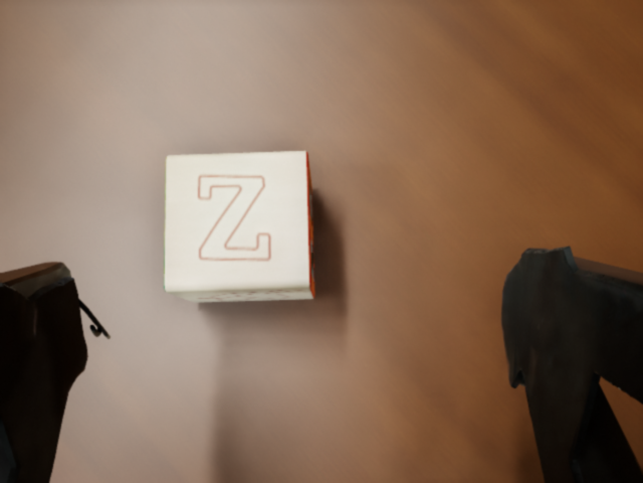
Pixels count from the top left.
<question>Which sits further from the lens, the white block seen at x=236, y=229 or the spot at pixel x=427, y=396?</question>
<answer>The more distant is the spot at pixel x=427, y=396.</answer>
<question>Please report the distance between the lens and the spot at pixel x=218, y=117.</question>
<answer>It's 16.7 cm away.</answer>
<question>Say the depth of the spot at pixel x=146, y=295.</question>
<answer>I'd estimate 15.9 cm.</answer>
